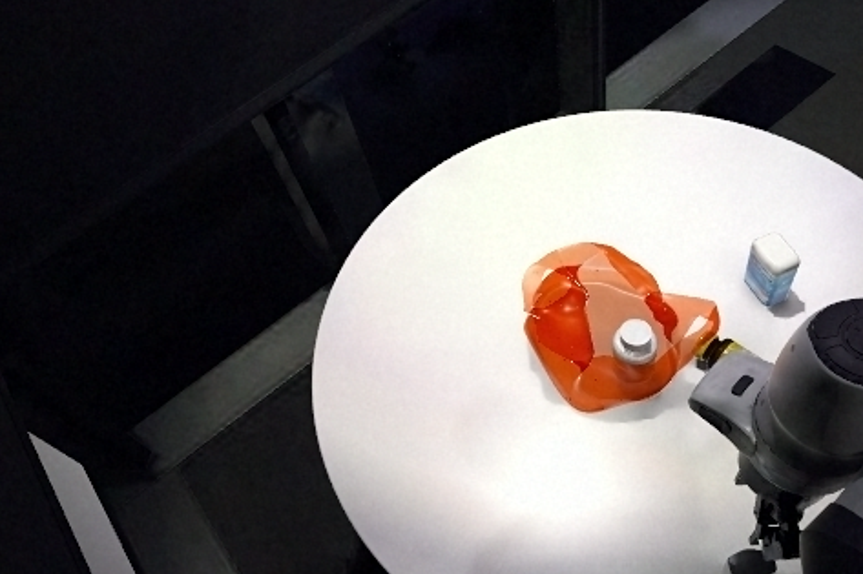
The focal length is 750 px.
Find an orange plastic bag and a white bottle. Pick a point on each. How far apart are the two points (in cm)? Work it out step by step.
Orange plastic bag: pixel (582, 348), depth ≈ 96.9 cm
White bottle: pixel (644, 359), depth ≈ 95.6 cm
Offset across the image ≈ 7.7 cm
Depth offset = 96.9 − 95.6 = 1.3 cm
Straight-line distance = √(offset across the image² + depth offset²) = √(7.7² + 1.3²) = 7.8 cm
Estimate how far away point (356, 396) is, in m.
1.09
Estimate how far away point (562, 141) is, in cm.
129.5
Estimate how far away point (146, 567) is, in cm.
211.9
